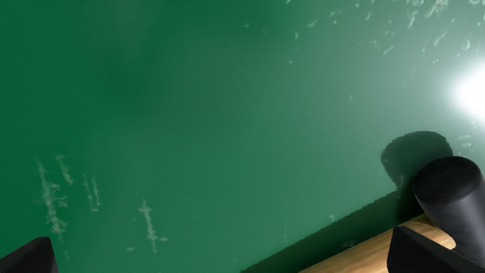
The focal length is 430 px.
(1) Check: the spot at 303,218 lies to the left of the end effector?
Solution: nope
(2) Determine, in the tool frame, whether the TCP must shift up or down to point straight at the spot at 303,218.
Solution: down
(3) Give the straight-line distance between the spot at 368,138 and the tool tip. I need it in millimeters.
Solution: 155
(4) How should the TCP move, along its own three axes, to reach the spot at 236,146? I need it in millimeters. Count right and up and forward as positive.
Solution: 7, -39, 126
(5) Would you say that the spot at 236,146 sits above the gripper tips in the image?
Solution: yep
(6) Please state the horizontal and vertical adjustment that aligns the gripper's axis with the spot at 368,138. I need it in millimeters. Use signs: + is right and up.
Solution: 84, -35
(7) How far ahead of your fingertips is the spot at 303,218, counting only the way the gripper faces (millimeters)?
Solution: 126
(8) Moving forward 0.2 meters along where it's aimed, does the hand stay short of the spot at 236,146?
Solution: nope
